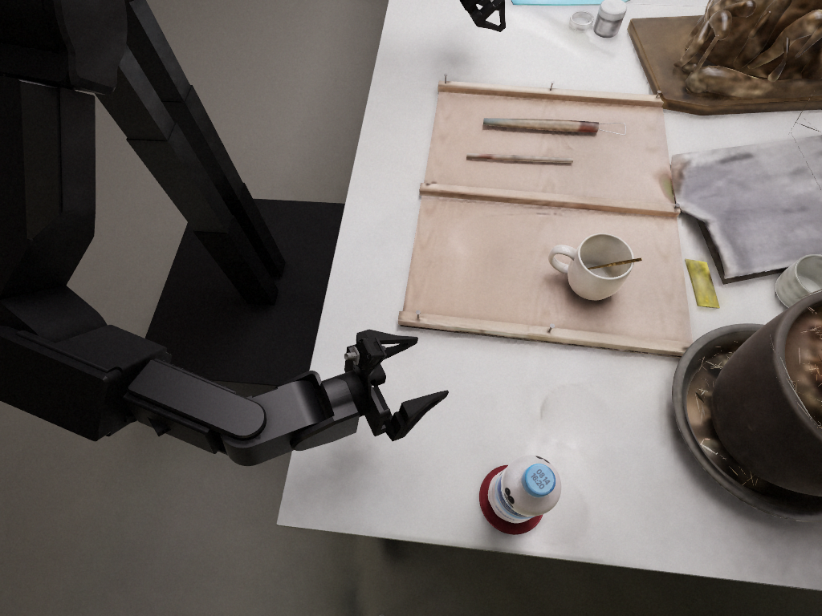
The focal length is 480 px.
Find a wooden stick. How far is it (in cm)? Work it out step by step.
Position in the image: (536, 158)
Edges: (466, 155), (573, 160)
Size in pixels = sqrt((573 - 466)**2 + (160 - 155)**2) = 107 px
Physical size ~ 20.2 cm
Depth = focal length * physical size / size in pixels = 480 * 20.2 / 107 = 90.6 cm
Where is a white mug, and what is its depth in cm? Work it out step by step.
Position in the image: (583, 285)
Edges: (569, 283), (620, 238)
Size in pixels = sqrt((620 - 569)**2 + (283 - 238)**2) = 68 px
Physical size ~ 10.3 cm
Depth = focal length * physical size / size in pixels = 480 * 10.3 / 68 = 72.7 cm
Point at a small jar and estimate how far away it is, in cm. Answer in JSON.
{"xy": [608, 27], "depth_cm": 106.5}
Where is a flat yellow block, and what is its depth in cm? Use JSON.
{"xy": [701, 277], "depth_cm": 80.1}
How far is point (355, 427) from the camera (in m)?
0.574
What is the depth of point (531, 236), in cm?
85.4
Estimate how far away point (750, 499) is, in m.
0.615
